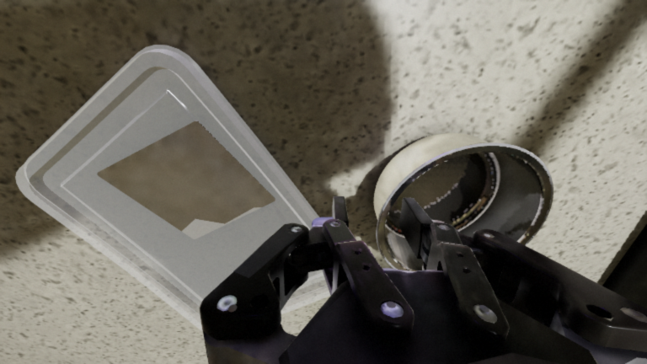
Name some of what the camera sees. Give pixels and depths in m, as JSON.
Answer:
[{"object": "clear plastic lid", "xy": [149, 153], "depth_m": 0.163}]

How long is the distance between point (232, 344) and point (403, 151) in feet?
0.47

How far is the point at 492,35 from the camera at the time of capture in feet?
0.49

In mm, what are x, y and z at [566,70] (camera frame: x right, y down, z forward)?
(154, -71, 161)

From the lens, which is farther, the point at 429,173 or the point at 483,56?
the point at 429,173

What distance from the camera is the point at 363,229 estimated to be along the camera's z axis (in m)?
0.22

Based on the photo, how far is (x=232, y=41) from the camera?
141mm

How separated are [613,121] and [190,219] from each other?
12.44 inches

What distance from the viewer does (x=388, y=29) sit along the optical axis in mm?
143

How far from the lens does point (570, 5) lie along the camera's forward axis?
0.14 meters

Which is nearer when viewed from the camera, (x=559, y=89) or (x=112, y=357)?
(x=559, y=89)

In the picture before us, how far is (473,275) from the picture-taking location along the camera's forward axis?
84 millimetres

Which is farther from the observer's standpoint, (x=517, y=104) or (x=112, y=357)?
(x=112, y=357)

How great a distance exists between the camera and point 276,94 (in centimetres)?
15.6

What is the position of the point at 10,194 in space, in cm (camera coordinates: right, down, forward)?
(-21.9, 0.9, 17.8)

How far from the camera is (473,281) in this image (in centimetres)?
8.1

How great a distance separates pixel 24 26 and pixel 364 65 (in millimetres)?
180

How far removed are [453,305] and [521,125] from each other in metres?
0.16
